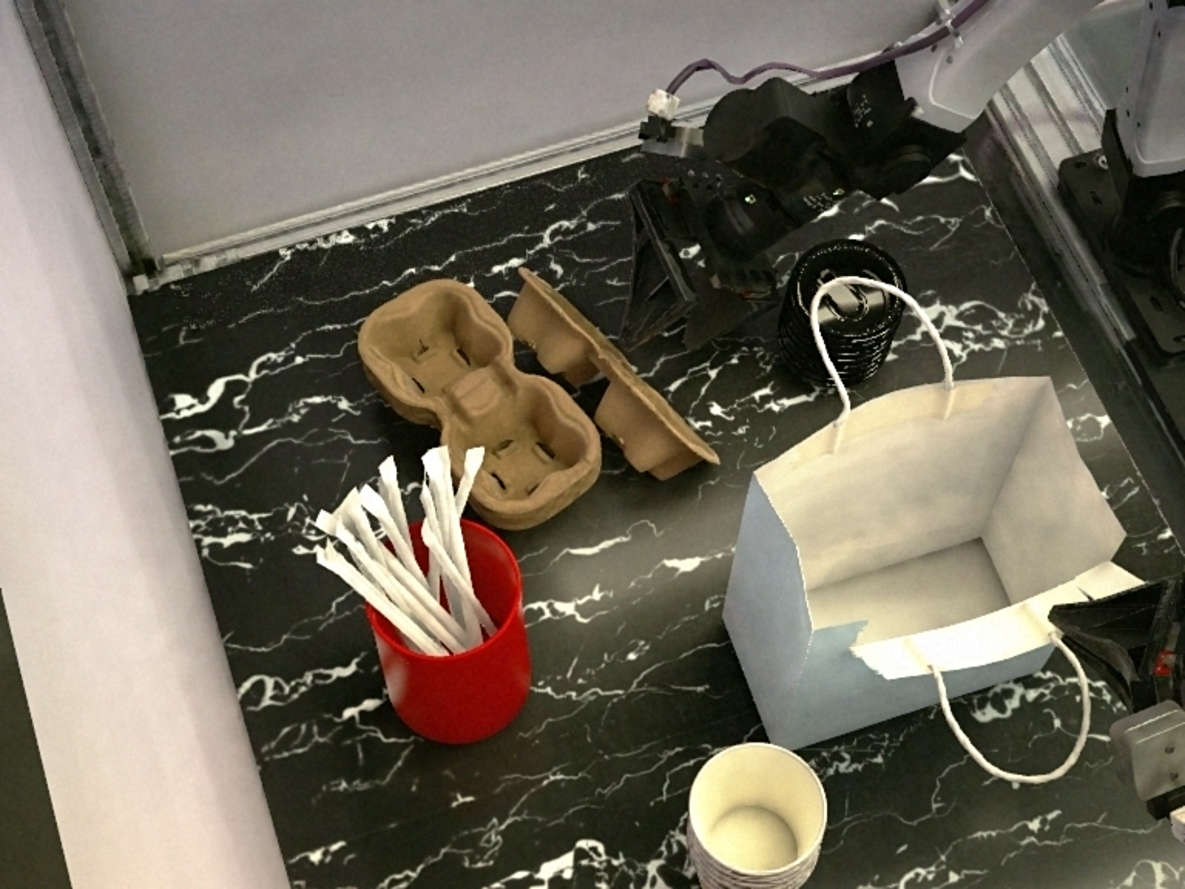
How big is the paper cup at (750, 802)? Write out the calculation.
Physical span ≈ 8.7 cm
Endpoints: (709, 760), (806, 858)
Span in pixels = √((806 - 709)² + (858 - 760)²) = 138 px
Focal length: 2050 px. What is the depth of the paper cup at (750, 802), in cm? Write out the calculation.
Depth = focal length · physical span / span in pixels = 2050 · 8.7 / 138 = 129.2 cm
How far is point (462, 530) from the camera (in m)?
1.410
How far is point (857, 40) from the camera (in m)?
1.833
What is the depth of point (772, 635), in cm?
138.3
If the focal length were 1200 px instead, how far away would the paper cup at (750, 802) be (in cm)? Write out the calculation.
Depth = focal length · physical span / span in pixels = 1200 · 8.7 / 138 = 75.7 cm
